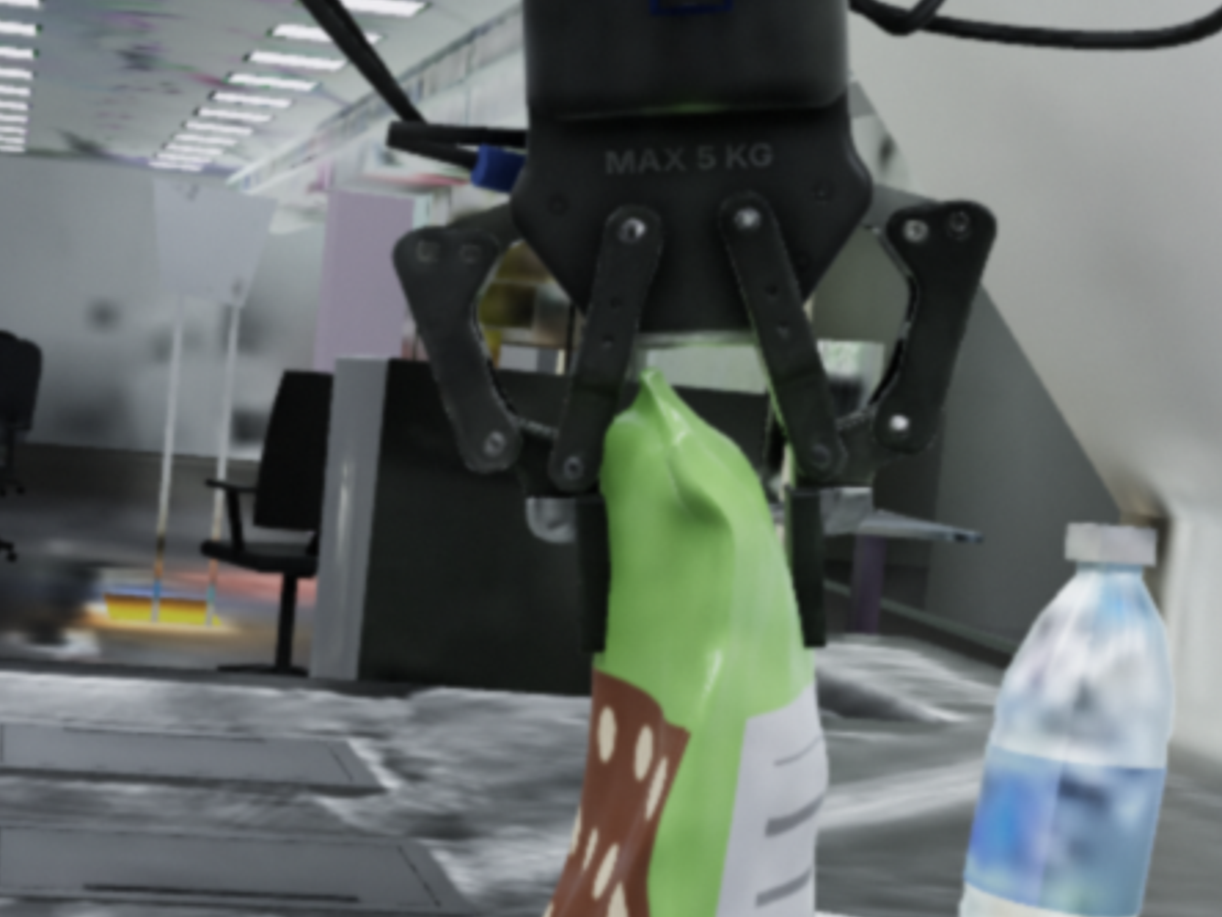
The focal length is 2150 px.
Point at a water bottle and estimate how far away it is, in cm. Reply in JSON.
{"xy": [1027, 846], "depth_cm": 76.9}
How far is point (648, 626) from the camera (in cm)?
48.0
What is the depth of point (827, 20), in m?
0.478
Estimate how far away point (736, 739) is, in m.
0.460
